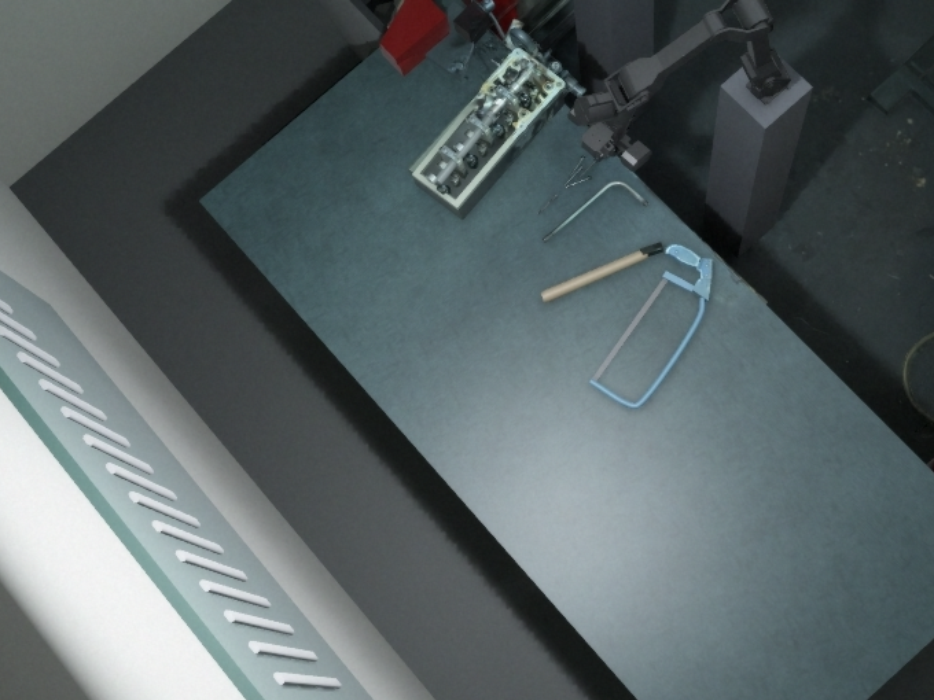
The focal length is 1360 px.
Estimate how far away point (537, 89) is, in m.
2.900
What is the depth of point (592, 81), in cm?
370.5
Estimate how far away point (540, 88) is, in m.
2.930
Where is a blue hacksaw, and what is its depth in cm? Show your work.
Position in the image: (698, 287)
Endpoints: (616, 401), (699, 256)
Size in pixels = sqrt((699 - 616)^2 + (401 - 256)^2) = 167 px
Actual size ≈ 35.5 cm
Distance from the camera = focal length * actual size / size in pixels = 1360 * 35.5 / 167 = 289.1 cm
